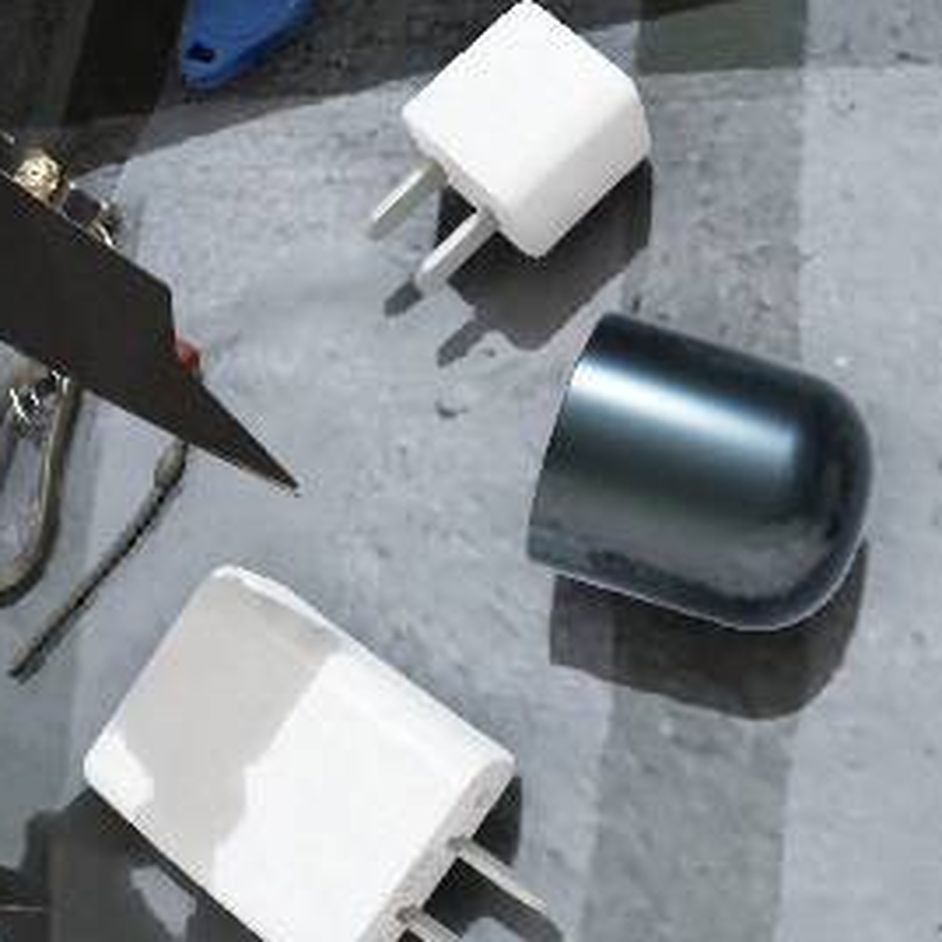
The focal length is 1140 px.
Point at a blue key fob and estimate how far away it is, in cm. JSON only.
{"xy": [243, 1], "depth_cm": 20.1}
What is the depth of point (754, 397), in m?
0.14
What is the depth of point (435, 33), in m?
0.20
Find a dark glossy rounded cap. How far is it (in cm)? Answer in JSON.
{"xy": [677, 467], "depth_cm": 14.0}
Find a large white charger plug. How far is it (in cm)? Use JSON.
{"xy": [264, 740], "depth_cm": 14.3}
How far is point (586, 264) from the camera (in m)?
0.18
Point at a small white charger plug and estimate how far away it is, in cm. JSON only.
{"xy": [527, 162], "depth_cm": 16.1}
